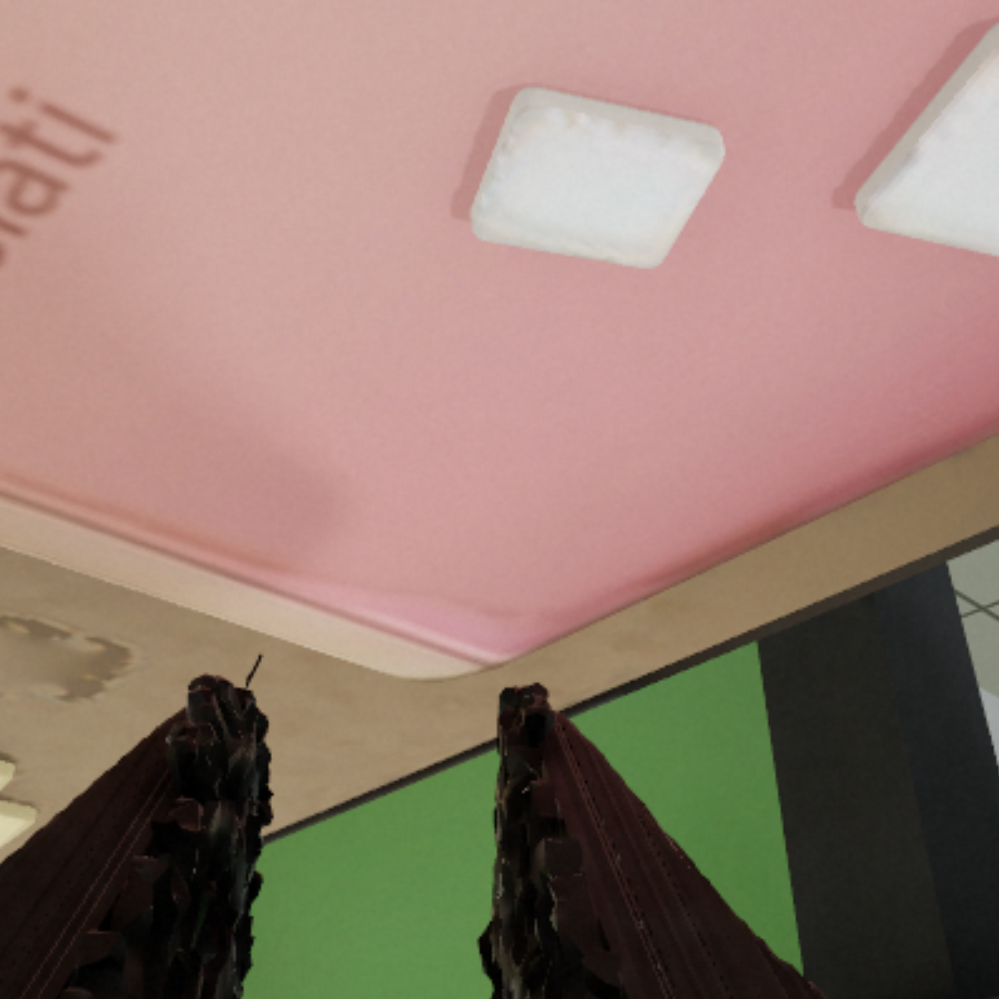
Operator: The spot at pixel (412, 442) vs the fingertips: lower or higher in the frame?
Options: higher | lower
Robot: higher
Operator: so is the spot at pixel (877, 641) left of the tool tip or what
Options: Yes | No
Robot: No
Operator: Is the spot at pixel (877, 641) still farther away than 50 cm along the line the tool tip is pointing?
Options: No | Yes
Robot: No
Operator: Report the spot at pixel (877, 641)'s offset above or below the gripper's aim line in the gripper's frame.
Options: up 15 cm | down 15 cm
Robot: down 15 cm
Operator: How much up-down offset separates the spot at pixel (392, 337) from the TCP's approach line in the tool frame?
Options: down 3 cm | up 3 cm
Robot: up 3 cm
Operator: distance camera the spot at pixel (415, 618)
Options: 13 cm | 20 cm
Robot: 13 cm
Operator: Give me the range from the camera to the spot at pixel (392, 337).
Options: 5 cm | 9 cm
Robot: 9 cm
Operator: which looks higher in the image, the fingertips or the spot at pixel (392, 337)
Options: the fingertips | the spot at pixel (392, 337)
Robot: the spot at pixel (392, 337)
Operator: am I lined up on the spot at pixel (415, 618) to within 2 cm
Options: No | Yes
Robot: Yes
